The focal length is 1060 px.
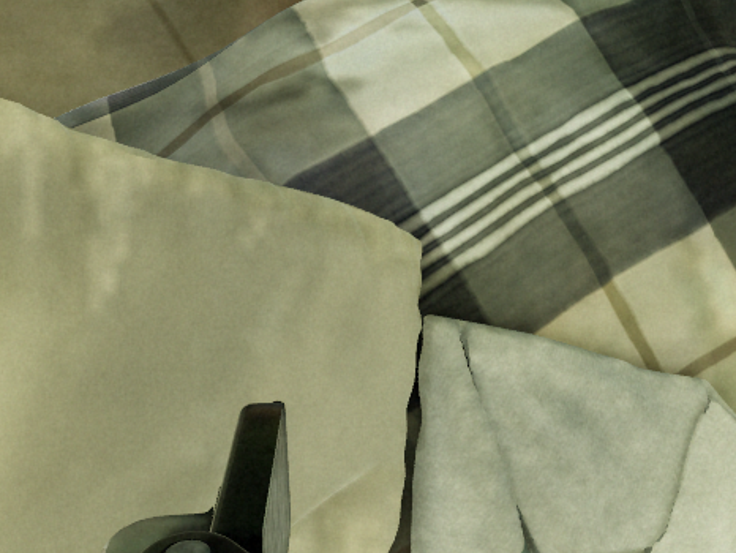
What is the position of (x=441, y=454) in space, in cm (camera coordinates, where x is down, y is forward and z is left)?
(10.7, 63.3, -4.4)

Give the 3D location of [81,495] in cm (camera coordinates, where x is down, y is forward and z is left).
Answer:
(7.1, 34.6, 9.2)

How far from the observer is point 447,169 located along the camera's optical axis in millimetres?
658

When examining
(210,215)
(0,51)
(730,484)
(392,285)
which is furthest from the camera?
(0,51)

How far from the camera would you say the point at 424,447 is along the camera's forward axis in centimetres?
63.7

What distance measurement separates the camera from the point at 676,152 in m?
0.670

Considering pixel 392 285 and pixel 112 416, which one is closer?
pixel 112 416

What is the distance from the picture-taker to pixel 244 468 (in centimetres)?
13.5

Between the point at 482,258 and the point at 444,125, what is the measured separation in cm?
8.7

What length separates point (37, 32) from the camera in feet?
4.346

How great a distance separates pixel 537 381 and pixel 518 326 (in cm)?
3.8

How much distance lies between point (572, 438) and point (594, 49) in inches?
9.83

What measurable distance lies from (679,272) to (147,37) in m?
0.872

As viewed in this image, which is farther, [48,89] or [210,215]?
[48,89]

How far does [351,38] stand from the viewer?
2.312ft

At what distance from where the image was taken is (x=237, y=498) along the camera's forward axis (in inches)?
5.04

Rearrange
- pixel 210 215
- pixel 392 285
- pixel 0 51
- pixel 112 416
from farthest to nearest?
1. pixel 0 51
2. pixel 392 285
3. pixel 210 215
4. pixel 112 416

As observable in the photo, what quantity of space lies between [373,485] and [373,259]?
0.151 meters

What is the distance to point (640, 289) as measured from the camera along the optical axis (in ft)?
2.173

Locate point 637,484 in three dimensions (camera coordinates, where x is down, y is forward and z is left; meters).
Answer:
(0.127, 0.639, -0.165)

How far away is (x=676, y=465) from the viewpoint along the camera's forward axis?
643 mm

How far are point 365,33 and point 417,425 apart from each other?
0.861 ft

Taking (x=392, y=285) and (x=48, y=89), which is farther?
(x=48, y=89)
